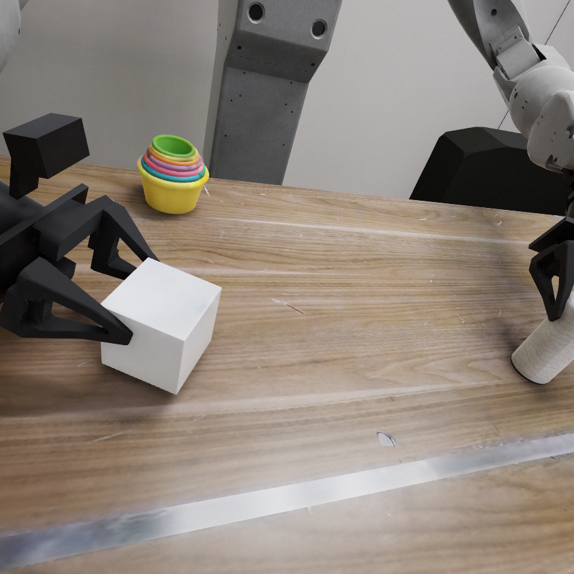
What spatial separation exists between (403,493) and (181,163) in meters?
0.415

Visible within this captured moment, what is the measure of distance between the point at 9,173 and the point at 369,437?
51.2 cm

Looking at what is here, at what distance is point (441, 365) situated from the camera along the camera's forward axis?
459 millimetres

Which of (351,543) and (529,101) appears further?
(529,101)

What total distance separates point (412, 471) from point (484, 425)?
107mm

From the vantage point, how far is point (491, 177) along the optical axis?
176.8cm

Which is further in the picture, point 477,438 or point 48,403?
point 477,438

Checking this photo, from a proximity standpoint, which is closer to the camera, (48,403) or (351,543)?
(351,543)

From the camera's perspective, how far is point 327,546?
11.39 inches

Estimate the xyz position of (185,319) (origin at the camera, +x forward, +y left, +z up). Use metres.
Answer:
(0.309, 0.073, -0.024)

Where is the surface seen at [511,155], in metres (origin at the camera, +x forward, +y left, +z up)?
(1.718, -0.886, 0.519)

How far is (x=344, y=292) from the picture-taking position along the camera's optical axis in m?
0.514

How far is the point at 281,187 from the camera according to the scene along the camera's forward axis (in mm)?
677

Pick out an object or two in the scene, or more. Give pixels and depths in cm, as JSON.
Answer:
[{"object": "white string spool", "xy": [568, 344], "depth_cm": 43.4}, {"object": "white cube", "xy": [162, 351], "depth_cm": 30.8}, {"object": "green stacking cup", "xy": [166, 141], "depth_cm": 53.4}]

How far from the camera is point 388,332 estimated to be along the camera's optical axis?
1.571ft

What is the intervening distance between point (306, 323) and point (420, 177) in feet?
5.389

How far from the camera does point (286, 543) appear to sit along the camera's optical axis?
0.284 metres

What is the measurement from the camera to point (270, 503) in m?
0.302
